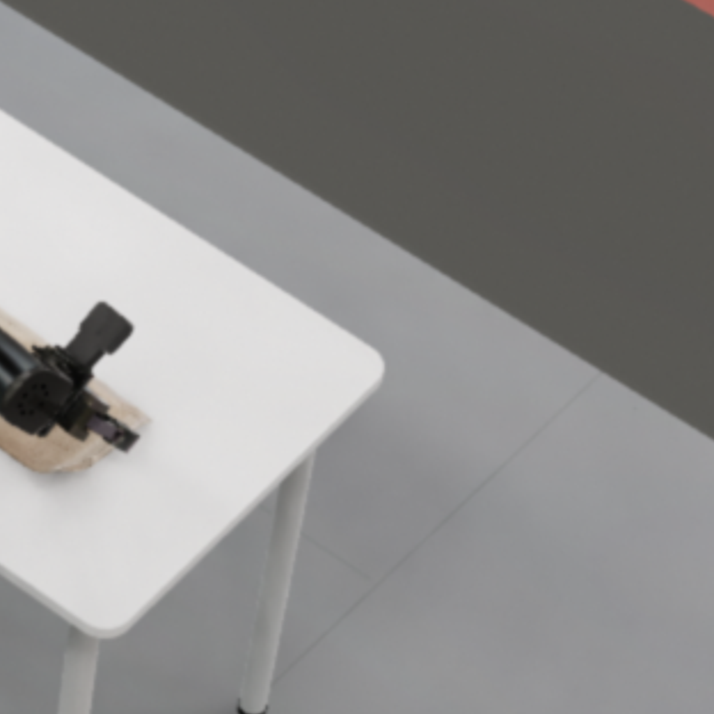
Which is at less depth: the surface at (152, 394) or the surface at (520, 696)? Answer: the surface at (152, 394)
Determine whether the surface at (257, 680) is positioned at a distance of less than 3 metres from the camera. Answer: no
Is the surface at (136, 332) further back in the scene than the surface at (506, 616)? Answer: no
